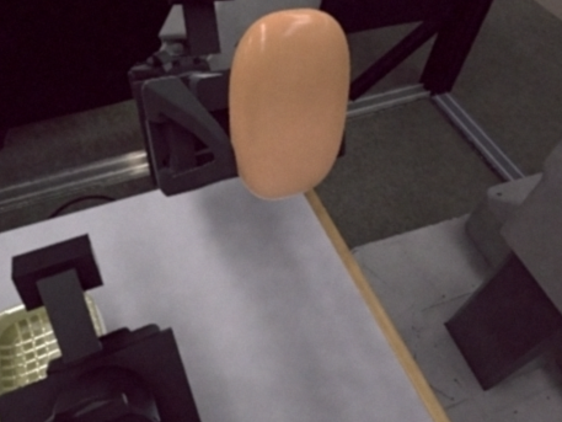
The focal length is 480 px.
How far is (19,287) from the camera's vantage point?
256mm

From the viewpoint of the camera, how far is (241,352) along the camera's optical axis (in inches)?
17.58

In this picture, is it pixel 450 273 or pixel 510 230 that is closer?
pixel 510 230

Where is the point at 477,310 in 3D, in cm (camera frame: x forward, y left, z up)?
(76.2, -30.6, -15.4)

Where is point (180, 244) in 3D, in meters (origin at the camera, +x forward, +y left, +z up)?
(0.506, 0.107, -0.035)

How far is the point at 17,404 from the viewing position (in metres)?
0.27

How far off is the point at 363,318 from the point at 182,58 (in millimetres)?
296

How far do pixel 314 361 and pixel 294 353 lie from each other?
0.02m

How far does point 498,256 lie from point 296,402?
2.057 feet

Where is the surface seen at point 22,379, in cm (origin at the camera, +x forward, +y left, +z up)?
(38.3, 20.5, -13.3)

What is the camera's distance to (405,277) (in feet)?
2.99

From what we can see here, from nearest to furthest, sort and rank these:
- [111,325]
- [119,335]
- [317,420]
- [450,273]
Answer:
[119,335] → [317,420] → [111,325] → [450,273]

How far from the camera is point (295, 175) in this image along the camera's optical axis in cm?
22.8

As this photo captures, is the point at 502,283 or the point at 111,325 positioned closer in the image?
the point at 111,325

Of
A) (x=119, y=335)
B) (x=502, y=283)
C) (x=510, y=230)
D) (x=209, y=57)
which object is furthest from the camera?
(x=502, y=283)

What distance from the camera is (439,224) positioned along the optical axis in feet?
3.25

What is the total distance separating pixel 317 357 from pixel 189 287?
141mm

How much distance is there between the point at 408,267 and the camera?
0.92m

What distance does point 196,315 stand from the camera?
1.518ft

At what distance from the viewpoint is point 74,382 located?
0.900 ft

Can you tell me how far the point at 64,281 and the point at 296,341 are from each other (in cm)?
25.2

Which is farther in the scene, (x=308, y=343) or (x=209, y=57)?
(x=308, y=343)

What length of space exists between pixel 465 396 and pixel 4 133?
1324 mm
